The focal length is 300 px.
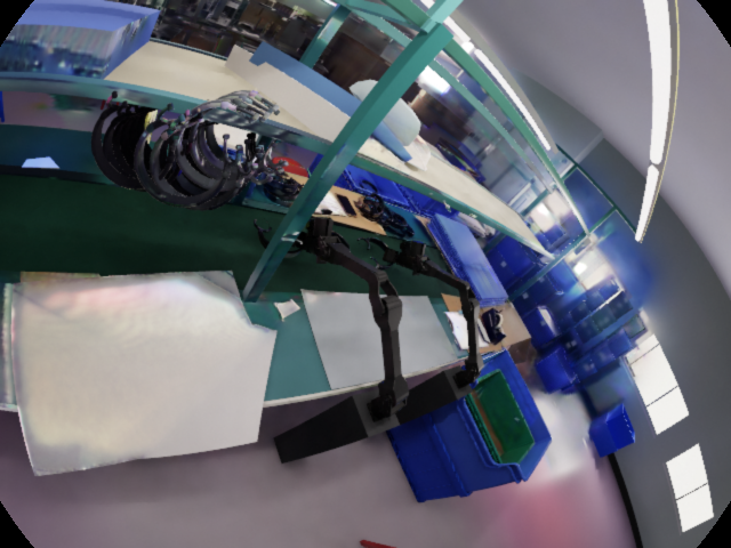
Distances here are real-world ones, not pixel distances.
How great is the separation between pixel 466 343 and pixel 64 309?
62.36 inches

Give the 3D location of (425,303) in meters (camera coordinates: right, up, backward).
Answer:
(0.292, -0.142, -1.419)

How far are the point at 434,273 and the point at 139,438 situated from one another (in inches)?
45.39

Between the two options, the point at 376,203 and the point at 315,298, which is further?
the point at 376,203

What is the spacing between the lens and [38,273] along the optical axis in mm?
432

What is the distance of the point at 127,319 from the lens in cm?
56.6

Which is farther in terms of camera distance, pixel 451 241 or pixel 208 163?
pixel 451 241

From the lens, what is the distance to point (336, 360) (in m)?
0.902

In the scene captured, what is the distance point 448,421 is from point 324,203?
1.284m

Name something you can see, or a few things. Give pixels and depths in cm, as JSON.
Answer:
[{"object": "green bin", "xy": [495, 389], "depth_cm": 164.1}, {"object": "blue bin", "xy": [465, 458], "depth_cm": 125.9}, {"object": "white sheet", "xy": [174, 387], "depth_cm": 55.4}]

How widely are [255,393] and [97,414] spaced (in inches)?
15.88

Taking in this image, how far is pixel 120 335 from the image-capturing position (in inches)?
20.95

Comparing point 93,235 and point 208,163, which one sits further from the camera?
point 93,235

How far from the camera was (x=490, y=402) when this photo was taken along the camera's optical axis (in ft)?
5.409

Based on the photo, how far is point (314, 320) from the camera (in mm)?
954

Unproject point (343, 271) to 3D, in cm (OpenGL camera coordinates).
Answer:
(-9.2, 1.2, -122.1)

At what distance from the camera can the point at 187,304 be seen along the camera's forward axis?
2.316 ft

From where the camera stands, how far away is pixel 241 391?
2.156 feet
